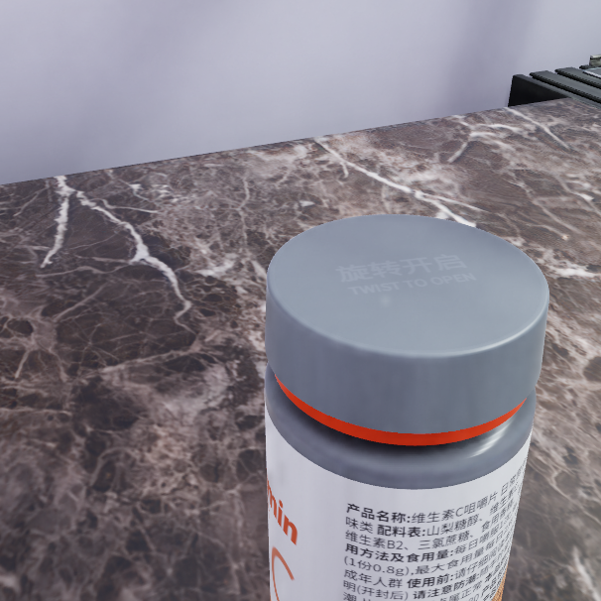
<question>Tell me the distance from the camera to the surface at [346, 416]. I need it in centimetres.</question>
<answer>12.3 centimeters.</answer>
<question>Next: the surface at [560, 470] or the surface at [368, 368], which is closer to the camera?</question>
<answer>The surface at [368, 368].</answer>
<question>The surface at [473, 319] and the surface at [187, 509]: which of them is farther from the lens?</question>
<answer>The surface at [187, 509].</answer>
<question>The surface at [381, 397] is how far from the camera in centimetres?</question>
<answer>11.9 centimeters.</answer>
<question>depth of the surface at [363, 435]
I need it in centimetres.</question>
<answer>12.5 centimeters.</answer>
